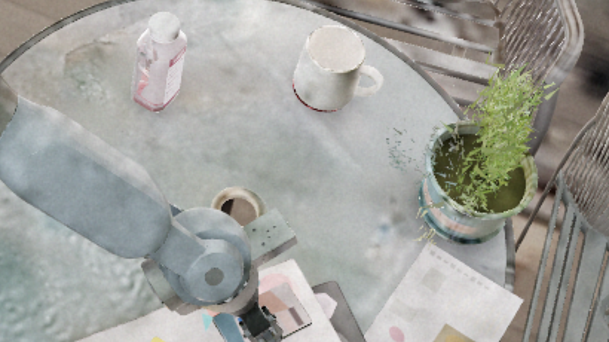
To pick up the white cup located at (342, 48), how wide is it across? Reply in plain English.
Maybe 0.4 feet.
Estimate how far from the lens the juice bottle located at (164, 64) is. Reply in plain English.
The camera is 5.6 feet from the juice bottle located at (164, 64).
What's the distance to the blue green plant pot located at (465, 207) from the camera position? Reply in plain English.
It's 5.4 feet away.
